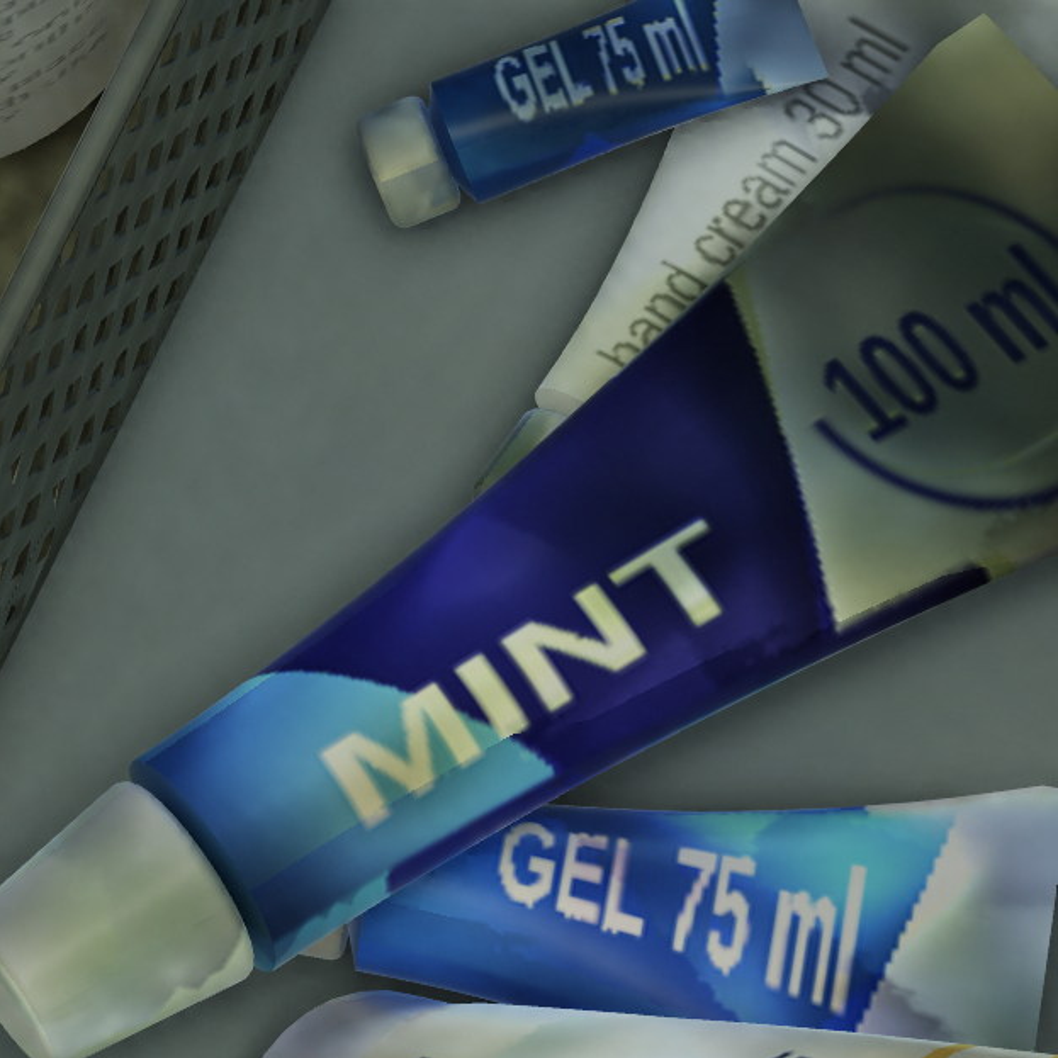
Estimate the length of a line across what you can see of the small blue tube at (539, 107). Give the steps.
Real span ≈ 5.0 cm
Endpoints: (370, 170), (802, 12)
Apparent span = √((802 − 370)² + (170 − 12)²) = 460 px
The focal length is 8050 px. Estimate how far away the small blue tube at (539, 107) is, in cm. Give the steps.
Distance from the camera = focal length × real span / apparent span = 8050 × 5.0 / 460 = 87.5 cm
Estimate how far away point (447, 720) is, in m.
0.829
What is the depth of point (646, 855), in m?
0.853
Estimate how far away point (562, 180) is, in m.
0.888
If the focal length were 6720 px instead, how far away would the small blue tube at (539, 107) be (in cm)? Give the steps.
Distance from the camera = focal length × real span / apparent span = 6720 × 5.0 / 460 = 73.0 cm
